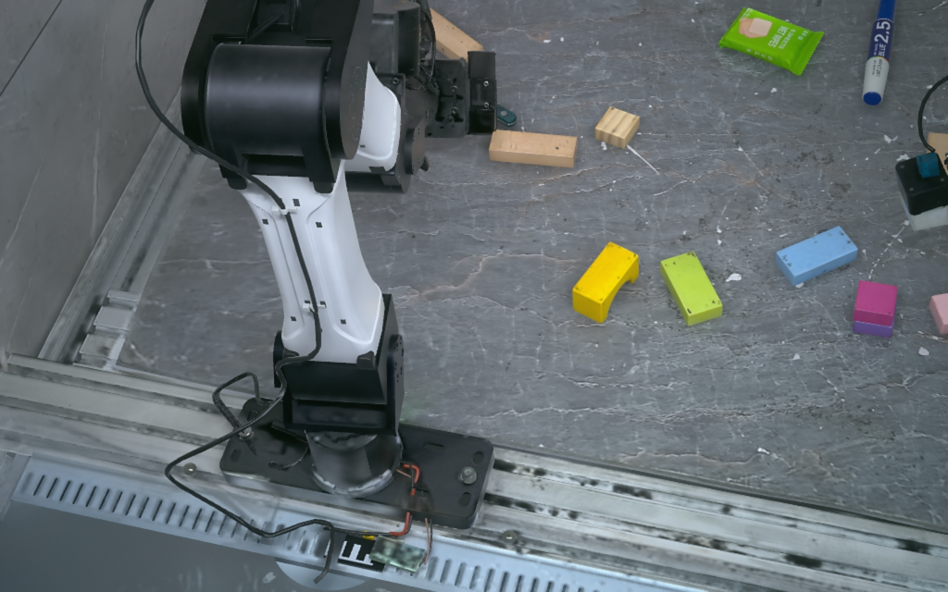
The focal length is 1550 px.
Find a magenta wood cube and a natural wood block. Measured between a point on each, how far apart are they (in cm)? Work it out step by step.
Magenta wood cube: pixel (876, 310), depth ≈ 120.8 cm
Natural wood block: pixel (614, 120), depth ≈ 137.1 cm
Difference in the image plane ≈ 25.2 cm
Depth difference = 137.1 − 120.8 = 16.3 cm
Distance = √(difference in the image plane² + depth difference²) = √(25.2² + 16.3²) = 30.0 cm
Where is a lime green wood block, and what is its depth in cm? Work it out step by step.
Position in the image: (696, 303)
Opposite edges: (673, 297), (709, 279)
Apparent size = √((709 − 673)² + (297 − 279)²) = 40 px
Real size ≈ 3.2 cm
Distance from the camera = focal length × real size / apparent size = 1550 × 3.2 / 40 = 124.0 cm
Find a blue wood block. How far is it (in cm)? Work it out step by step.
Position in the image: (799, 266)
Opposite edges: (780, 270), (851, 240)
Apparent size = √((851 − 780)² + (270 − 240)²) = 77 px
Real size ≈ 6.3 cm
Distance from the camera = focal length × real size / apparent size = 1550 × 6.3 / 77 = 126.8 cm
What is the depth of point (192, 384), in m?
1.25
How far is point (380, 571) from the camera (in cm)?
114.0
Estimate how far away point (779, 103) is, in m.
1.39
